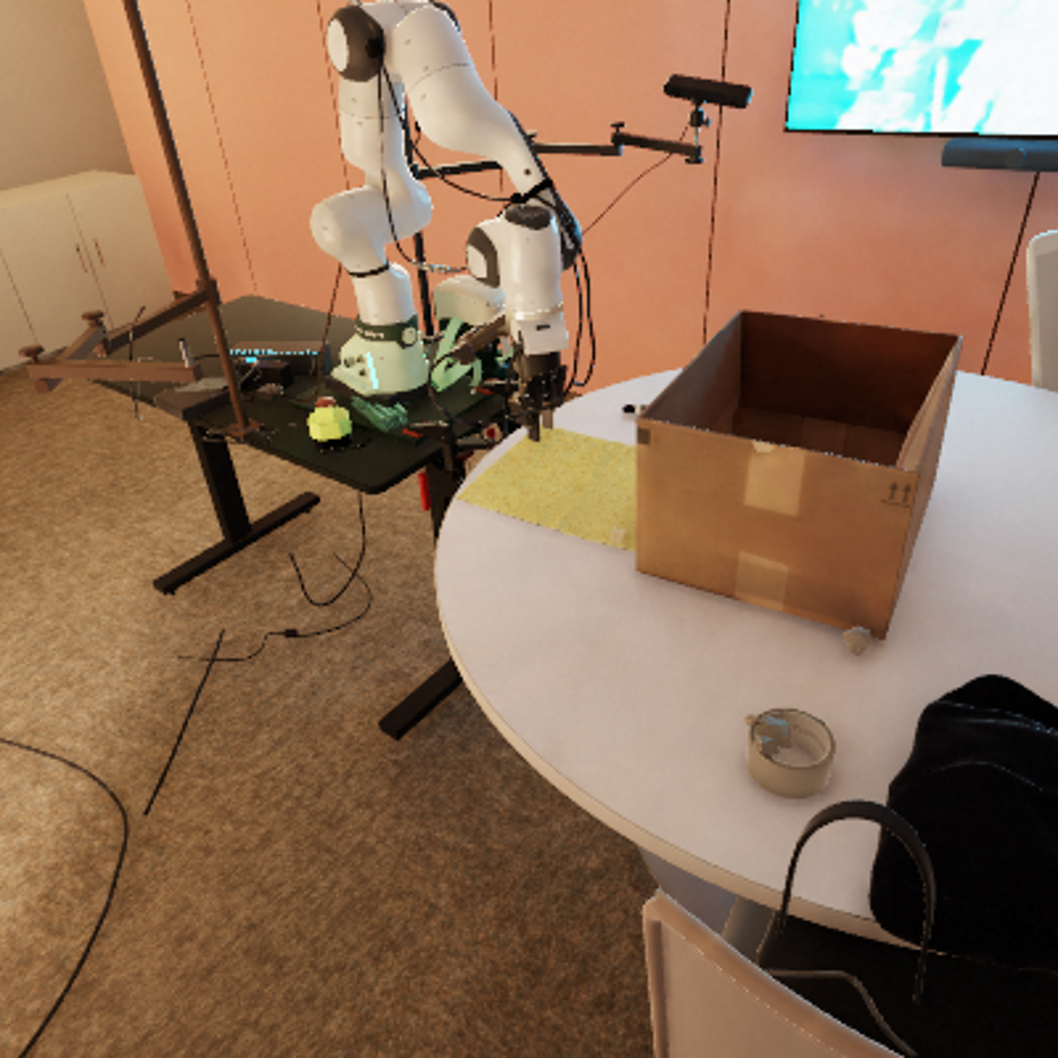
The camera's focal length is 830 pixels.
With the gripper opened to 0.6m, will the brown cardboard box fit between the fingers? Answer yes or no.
Yes.
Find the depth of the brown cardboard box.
Approx. 1.50m.
